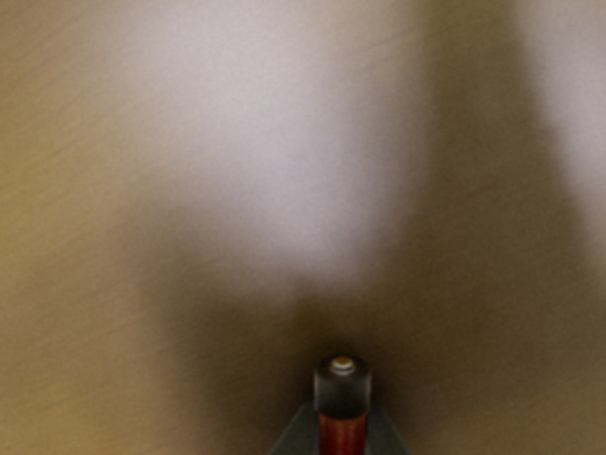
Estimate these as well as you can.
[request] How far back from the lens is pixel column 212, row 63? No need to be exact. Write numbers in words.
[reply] nine centimetres
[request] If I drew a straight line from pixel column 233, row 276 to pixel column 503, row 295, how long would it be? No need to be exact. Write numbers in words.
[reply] five centimetres
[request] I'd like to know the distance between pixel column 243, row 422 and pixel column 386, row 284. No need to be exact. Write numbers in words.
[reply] four centimetres
